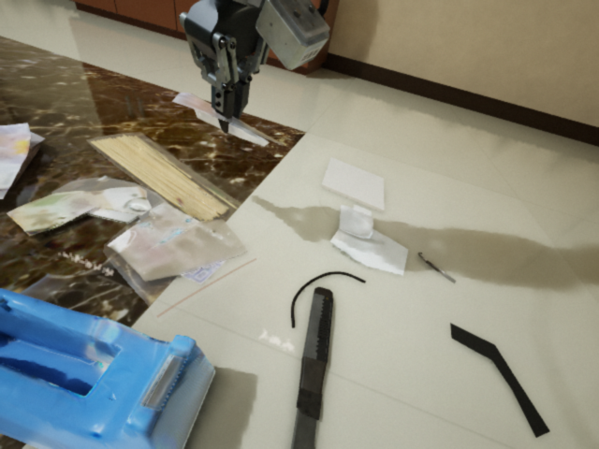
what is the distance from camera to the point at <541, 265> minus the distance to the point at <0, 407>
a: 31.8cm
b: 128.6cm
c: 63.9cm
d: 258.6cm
a
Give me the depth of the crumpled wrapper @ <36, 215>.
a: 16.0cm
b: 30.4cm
b
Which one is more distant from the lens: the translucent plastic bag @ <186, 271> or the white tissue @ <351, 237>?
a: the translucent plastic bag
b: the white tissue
b
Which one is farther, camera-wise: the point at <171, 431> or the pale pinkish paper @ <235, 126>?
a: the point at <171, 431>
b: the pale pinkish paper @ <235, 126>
b
